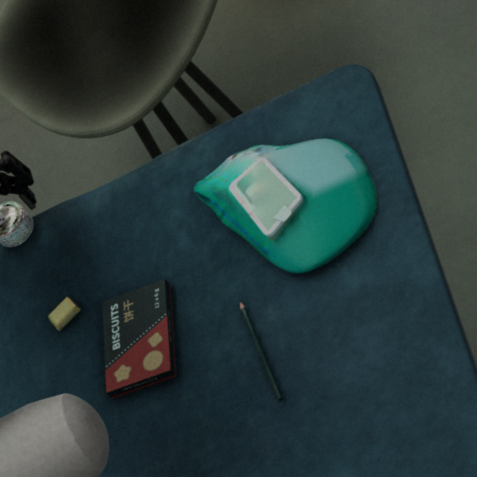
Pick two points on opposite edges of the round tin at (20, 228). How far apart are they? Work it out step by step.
True span ≈ 5.6 cm
Edges: (3, 245), (32, 218)
Apparent span = sqrt((32 - 3)^2 + (245 - 218)^2) = 40 px
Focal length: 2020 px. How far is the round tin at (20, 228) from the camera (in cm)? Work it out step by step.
Distance = focal length * true span / apparent span = 2020 * 5.6 / 40 = 282.8 cm
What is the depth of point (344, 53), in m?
3.820
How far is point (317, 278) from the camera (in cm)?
262.7
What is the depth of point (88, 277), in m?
2.793
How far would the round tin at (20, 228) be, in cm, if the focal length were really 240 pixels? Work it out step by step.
Distance = focal length * true span / apparent span = 240 * 5.6 / 40 = 33.6 cm
